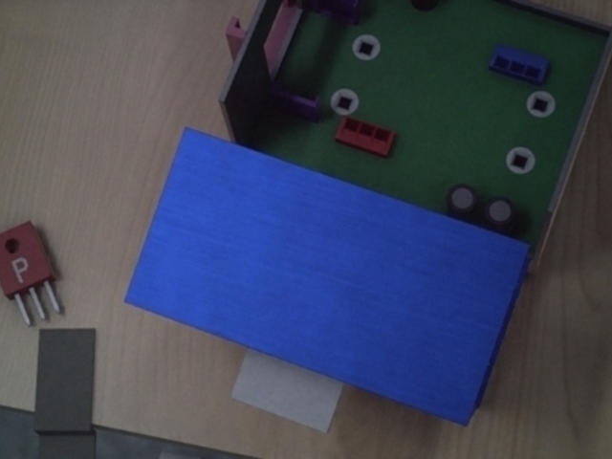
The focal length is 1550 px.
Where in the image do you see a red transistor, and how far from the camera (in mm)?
[25,277], 782 mm

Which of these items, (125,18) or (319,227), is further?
(125,18)

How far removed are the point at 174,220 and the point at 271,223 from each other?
1.61 inches

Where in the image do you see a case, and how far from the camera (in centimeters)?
(256,237), 64.4 centimeters

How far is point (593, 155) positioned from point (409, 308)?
0.674 ft

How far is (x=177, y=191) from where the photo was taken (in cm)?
65.0

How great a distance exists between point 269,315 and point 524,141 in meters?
0.204

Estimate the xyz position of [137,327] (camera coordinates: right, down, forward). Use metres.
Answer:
(-0.085, 0.049, 0.783)

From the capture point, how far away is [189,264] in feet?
2.123

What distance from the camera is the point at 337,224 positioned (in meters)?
0.639

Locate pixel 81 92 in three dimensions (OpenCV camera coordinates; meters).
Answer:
(-0.119, -0.073, 0.822)

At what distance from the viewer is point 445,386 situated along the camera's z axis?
62.9 cm

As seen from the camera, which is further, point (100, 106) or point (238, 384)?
point (100, 106)

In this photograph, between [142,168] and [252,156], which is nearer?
[252,156]

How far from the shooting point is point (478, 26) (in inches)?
31.52

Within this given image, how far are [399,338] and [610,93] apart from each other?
0.239m

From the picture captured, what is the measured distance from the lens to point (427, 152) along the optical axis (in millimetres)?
782

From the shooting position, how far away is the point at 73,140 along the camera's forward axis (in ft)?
2.672

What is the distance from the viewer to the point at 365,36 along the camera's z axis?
80.3 centimetres
